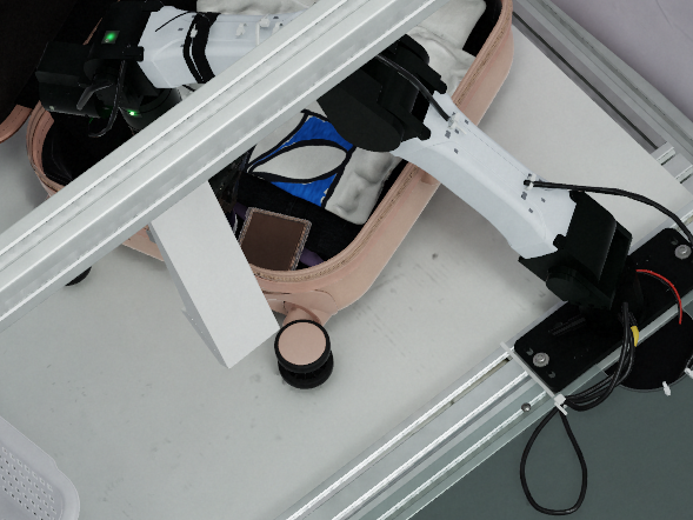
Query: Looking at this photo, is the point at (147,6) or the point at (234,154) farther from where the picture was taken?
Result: point at (147,6)
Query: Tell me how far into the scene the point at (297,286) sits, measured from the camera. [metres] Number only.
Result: 3.36
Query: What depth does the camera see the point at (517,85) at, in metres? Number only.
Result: 3.56
